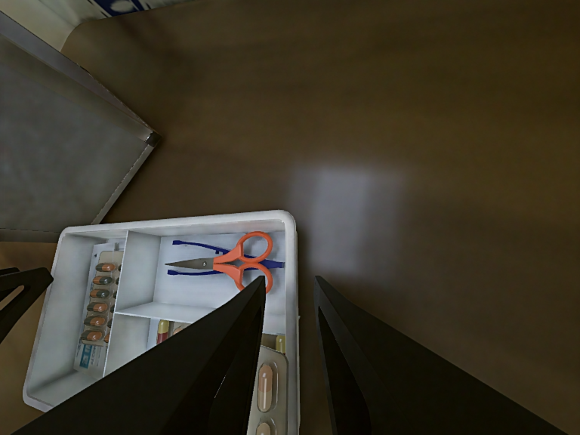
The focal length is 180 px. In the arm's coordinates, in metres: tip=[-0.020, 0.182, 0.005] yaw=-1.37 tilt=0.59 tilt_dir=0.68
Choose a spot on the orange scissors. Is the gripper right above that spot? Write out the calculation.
Orange scissors: at (212, 264)
Spot straight below the gripper: (292, 284)
Error right in the picture ≈ -0.071 m
Error up in the picture ≈ 0.008 m
Picture right, in the arm's axes = (cos(yaw), sin(yaw)) = (cos(-1.37), sin(-1.37)) = (0.199, -0.980)
Picture up, in the arm's axes = (-sin(yaw), cos(yaw)) = (0.980, 0.199)
Move = error right × picture right + error up × picture up = -0.071 × (0.199, -0.980) + 0.008 × (0.980, 0.199) = (-0.006, 0.071) m
Target = tip + move = (-0.020, 0.182) + (-0.006, 0.071) = (-0.026, 0.253) m
Distance to move = √((-0.006)² + 0.071²) = 0.071 m
Lined up (within 0.02 m)? 0.071 ≥ 0.02, so no
